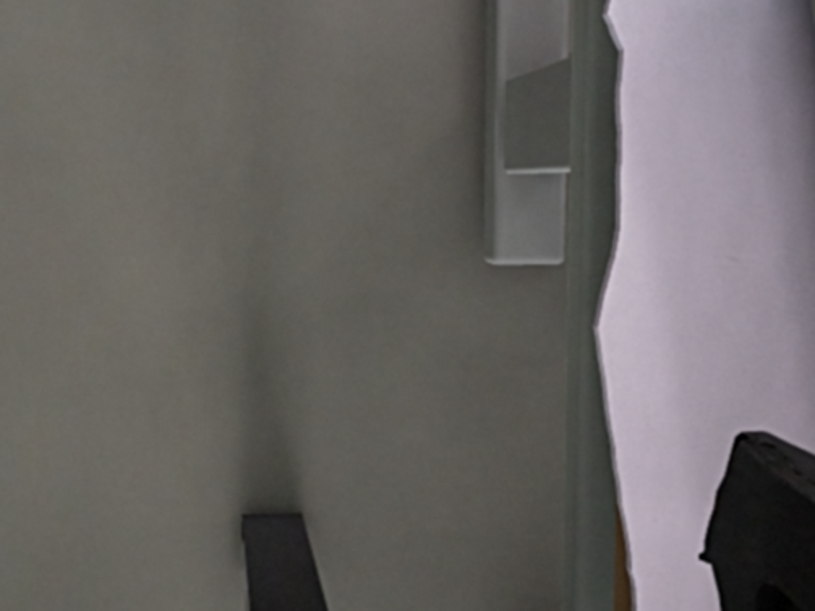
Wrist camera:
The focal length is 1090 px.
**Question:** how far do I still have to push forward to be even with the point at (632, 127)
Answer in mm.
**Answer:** 282mm.

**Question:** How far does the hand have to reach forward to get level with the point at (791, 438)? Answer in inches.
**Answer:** 8.9in.

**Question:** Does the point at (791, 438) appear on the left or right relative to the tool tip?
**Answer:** Right.

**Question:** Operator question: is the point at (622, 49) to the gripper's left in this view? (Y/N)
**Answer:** N.

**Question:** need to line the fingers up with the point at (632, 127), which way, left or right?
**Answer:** Right.

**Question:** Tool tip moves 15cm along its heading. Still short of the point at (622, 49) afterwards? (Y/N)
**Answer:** Y.

